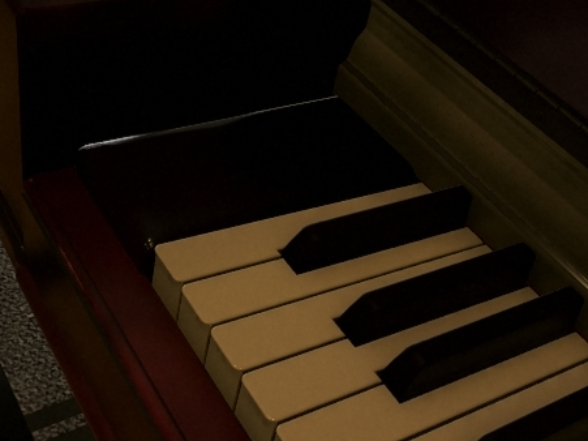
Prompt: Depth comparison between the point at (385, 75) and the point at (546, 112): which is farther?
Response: point at (385, 75)

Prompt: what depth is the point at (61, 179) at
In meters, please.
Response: 0.388

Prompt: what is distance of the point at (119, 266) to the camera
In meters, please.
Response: 0.352

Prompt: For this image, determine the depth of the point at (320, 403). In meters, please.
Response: 0.291

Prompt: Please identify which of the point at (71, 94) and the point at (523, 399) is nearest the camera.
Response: point at (523, 399)

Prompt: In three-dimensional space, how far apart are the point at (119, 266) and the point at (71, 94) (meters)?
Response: 0.080

